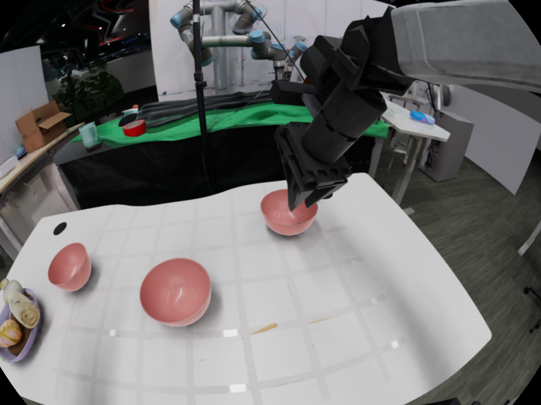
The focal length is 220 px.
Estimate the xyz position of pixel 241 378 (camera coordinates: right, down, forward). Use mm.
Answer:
(-39, 241, 225)

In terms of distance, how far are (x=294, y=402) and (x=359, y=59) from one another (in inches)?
15.04

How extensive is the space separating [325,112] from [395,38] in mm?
118

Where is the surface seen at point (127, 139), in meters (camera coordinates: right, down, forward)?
(-0.579, -0.257, 0.725)

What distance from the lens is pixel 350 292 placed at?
33.3cm

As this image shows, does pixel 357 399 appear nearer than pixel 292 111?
Yes

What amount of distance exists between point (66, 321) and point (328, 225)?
60.5 cm

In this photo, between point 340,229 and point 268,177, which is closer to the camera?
point 340,229

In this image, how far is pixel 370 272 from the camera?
364mm

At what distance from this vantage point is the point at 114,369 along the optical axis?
0.202 m

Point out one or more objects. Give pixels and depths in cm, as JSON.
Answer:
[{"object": "pink bowl", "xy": [163, 297], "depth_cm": 31.1}, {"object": "red tape", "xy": [128, 132], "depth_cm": 70.6}, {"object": "mug", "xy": [91, 143], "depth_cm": 69.8}]

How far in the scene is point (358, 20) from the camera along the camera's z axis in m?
0.127

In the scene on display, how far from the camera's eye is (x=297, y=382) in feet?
0.720

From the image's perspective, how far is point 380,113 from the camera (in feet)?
0.614

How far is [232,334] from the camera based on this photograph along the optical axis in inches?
11.03

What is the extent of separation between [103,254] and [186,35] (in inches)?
51.91

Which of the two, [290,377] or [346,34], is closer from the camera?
[346,34]

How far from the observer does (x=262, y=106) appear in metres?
0.949
